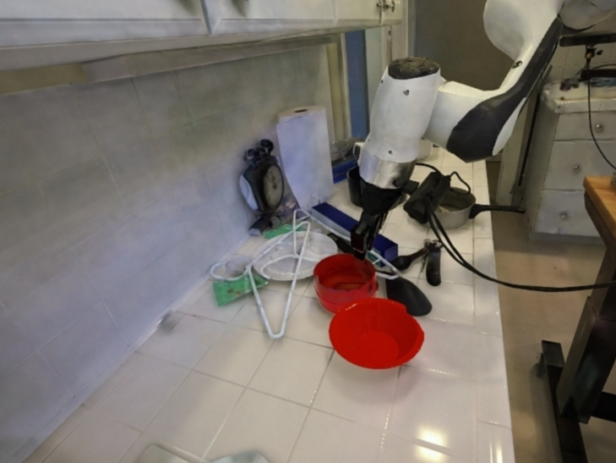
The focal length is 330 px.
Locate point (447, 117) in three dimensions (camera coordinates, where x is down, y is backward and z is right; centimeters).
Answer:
(-16.9, -49.0, 20.6)

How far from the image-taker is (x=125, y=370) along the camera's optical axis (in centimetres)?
59.0

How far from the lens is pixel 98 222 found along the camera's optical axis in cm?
55.5

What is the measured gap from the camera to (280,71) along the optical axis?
1.057 metres

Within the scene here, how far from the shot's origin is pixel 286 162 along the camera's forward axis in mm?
969

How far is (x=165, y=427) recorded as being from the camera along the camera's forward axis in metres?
0.486

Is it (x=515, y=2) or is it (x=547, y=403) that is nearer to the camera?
(x=515, y=2)

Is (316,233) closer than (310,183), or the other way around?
(316,233)

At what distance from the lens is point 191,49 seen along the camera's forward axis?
0.561 m

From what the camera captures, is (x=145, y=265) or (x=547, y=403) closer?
(x=145, y=265)

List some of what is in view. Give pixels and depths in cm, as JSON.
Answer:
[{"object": "black clock", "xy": [256, 188], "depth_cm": 89.4}, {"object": "red bowl", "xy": [357, 278], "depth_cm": 67.3}, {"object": "white paper towel roll", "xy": [309, 167], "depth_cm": 101.8}, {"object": "black utensil", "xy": [433, 260], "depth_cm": 72.3}]

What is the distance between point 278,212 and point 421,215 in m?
0.542

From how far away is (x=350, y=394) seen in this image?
49.1 cm

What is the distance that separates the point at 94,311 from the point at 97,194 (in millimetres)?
198

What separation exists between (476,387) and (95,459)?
546 millimetres

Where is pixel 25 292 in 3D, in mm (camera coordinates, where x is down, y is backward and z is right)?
(86, -468, -401)

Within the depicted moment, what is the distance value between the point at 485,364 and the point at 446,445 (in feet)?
0.483

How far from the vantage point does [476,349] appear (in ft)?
1.738
